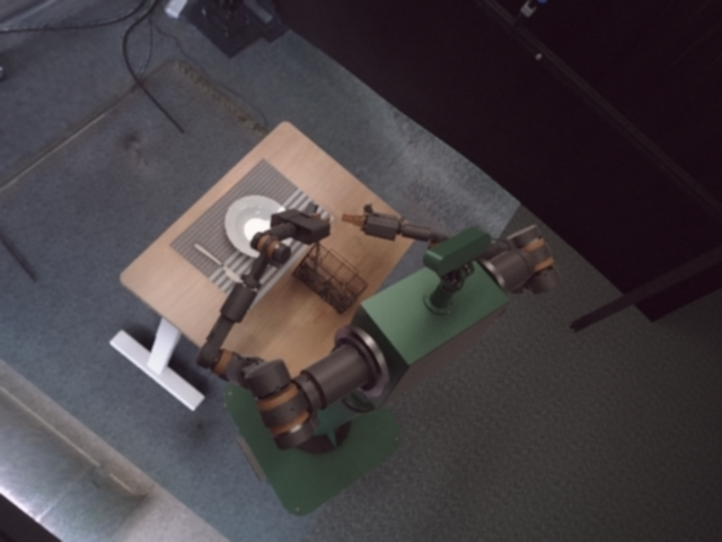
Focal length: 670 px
please estimate depth for the spot at (3, 204) Answer: Approximately 8.0 feet.
Where along the depth axis is the spot at (596, 359), counting from the camera? Answer: Approximately 10.3 feet.
Can you tell if the spot at (164, 482) is closer to the camera than the spot at (473, 7)? True or false? Answer: True.
Farther one, the spot at (186, 223) or the spot at (671, 278)? Answer: The spot at (671, 278).
Quick sanity check: the spot at (654, 239) more than 5 feet out from the camera? True or false? Answer: True.
